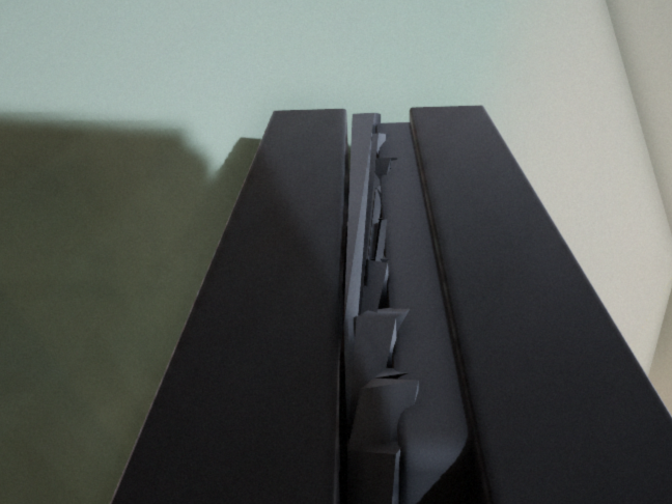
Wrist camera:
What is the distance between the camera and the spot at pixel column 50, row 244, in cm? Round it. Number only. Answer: 8
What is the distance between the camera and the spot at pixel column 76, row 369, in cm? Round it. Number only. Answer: 8
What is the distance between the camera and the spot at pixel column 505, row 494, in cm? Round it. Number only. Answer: 3
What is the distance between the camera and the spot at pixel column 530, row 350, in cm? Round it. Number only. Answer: 4
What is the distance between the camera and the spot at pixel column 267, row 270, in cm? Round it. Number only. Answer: 5
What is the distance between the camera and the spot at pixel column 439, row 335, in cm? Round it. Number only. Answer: 4
